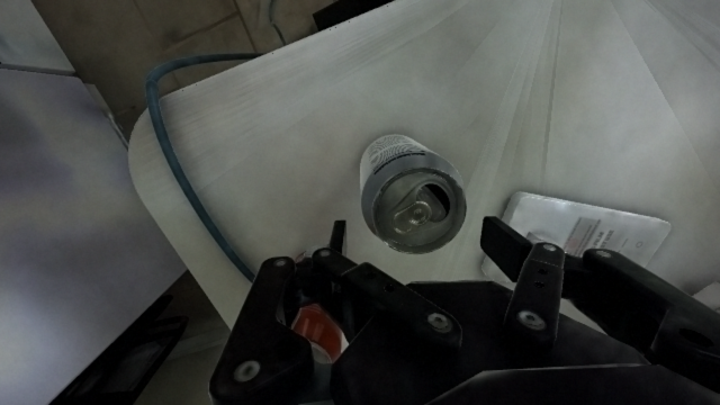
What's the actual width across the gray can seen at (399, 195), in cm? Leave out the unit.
5.9
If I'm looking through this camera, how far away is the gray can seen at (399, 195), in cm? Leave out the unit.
14.3
